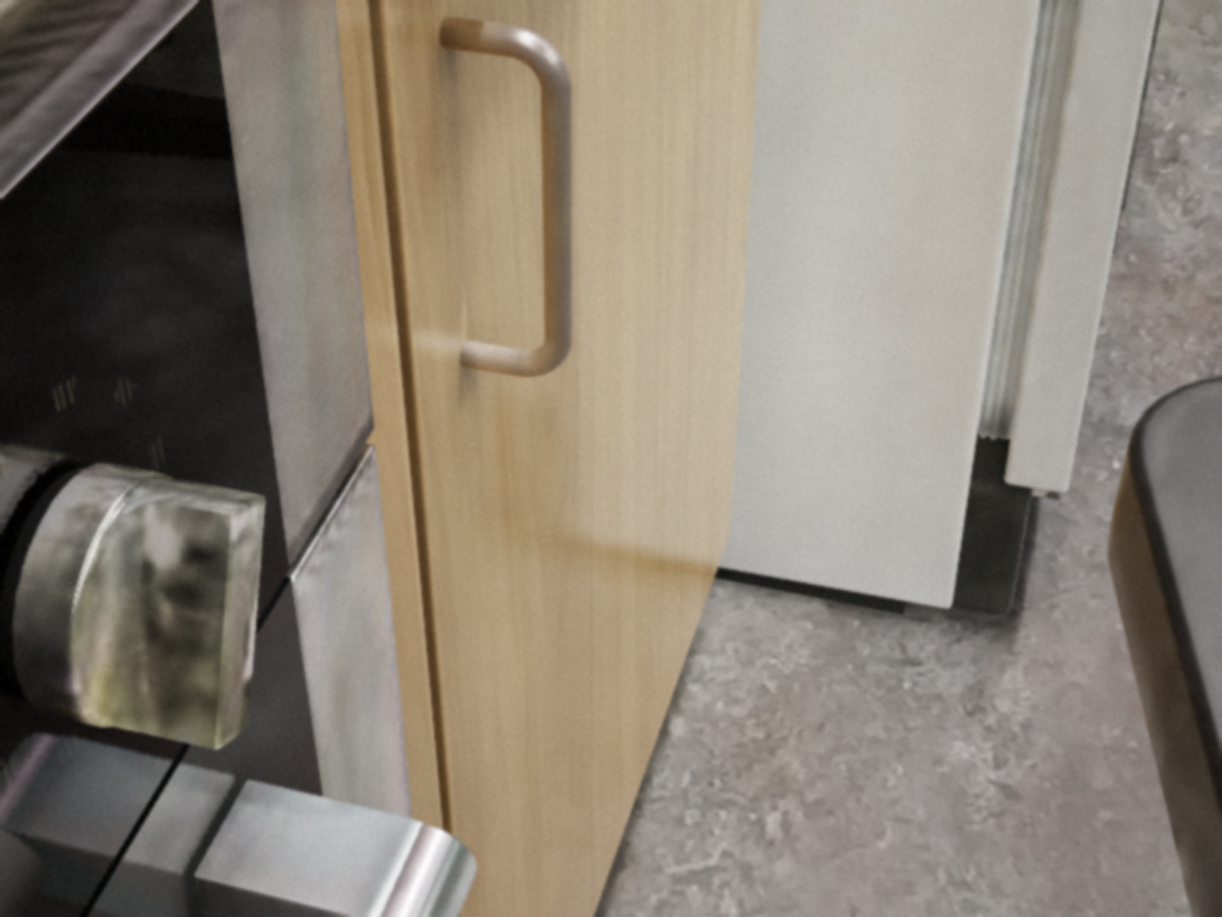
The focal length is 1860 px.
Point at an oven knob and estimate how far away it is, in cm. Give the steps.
Pixel: (94, 615)
Endpoints: (111, 725), (161, 473)
Apparent size = √((161 − 111)² + (725 − 473)²) = 257 px
Physical size ≈ 3.7 cm
Distance = focal length × physical size ÷ apparent size = 1860 × 3.7 ÷ 257 = 26.8 cm
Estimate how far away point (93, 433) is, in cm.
27.4
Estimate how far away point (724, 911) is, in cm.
105.0
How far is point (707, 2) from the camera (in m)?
0.775
